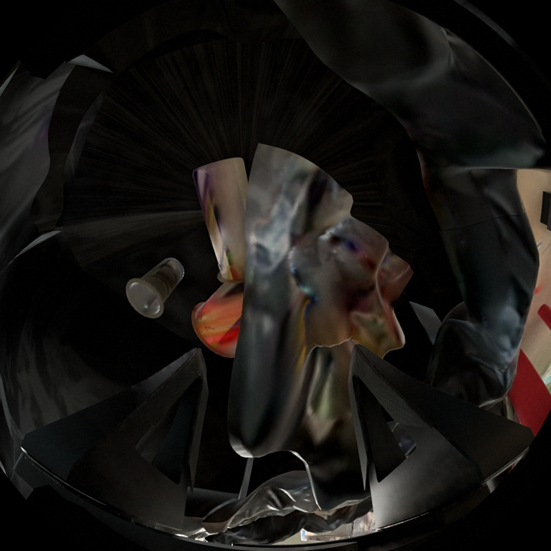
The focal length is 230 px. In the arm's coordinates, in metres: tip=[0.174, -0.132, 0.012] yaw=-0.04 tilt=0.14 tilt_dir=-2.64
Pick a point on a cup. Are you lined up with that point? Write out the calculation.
Cup: at (148, 295)
Where the gripper would land: (285, 296)
Offset right in the image ≈ -0.128 m
Offset up in the image ≈ -0.023 m
Image right, in the arm's axes = (cos(yaw), sin(yaw)) = (cos(-0.04), sin(-0.04)) = (0.999, -0.040)
Image up, in the arm's axes = (-sin(yaw), cos(yaw)) = (0.040, 0.999)
Move = offset right × image right + offset up × image up = -0.128 × (0.999, -0.040) + (-0.023) × (0.040, 0.999) = (-0.129, -0.018) m
New position = tip + move = (0.174, -0.132) + (-0.129, -0.018) = (0.045, -0.150) m
Length of the move = √((-0.129)² + (-0.018)²) = 0.130 m
Lined up (within 0.02 m)? 0.130 ≥ 0.02, so no
